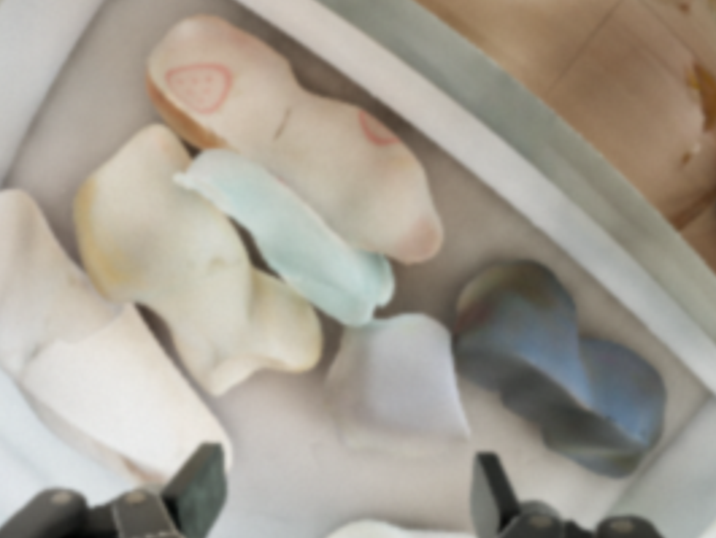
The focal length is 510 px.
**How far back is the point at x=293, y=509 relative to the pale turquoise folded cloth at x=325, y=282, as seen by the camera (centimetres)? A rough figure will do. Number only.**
8

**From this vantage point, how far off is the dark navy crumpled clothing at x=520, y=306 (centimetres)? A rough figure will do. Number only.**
21

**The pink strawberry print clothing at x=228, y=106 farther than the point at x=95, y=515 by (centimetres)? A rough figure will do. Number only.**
10

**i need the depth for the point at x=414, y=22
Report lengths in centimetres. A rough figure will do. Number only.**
12

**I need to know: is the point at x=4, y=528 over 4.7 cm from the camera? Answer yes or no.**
yes

